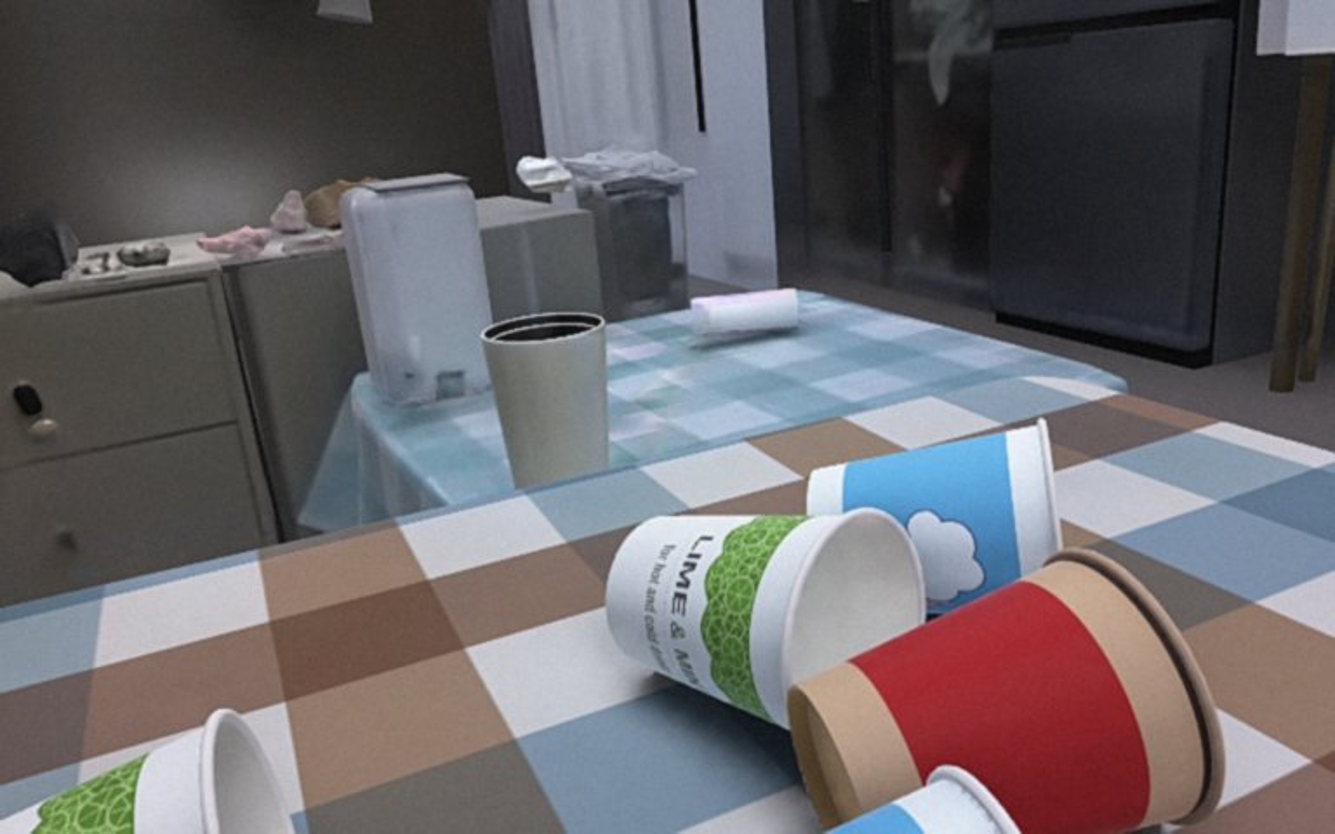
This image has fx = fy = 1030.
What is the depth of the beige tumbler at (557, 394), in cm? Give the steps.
Real size ~ 7.1 cm
Endpoints: (497, 408), (606, 384)
Apparent size = sqrt((606 - 497)**2 + (408 - 384)**2) = 112 px
Depth = focal length * real size / apparent size = 1030 * 7.1 / 112 = 65.3 cm
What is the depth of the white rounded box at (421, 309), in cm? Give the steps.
Real size ~ 20.2 cm
Endpoints: (403, 179), (434, 396)
Apparent size = sqrt((434 - 403)**2 + (396 - 179)**2) = 219 px
Depth = focal length * real size / apparent size = 1030 * 20.2 / 219 = 95.0 cm
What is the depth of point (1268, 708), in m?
0.305
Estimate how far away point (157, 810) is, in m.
0.202
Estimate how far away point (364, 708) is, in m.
0.346
